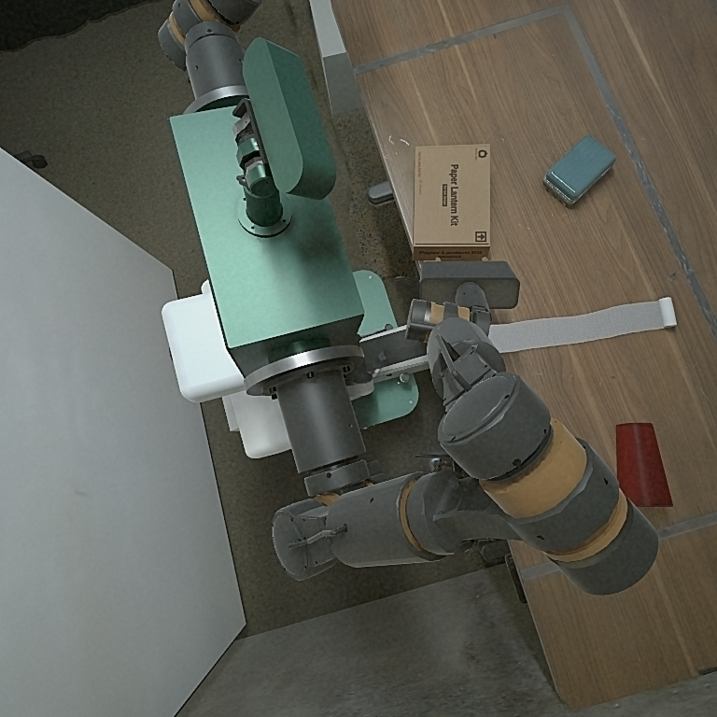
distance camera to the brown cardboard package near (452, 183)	91 centimeters.
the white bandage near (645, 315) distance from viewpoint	90 centimeters.
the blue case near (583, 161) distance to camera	91 centimeters.
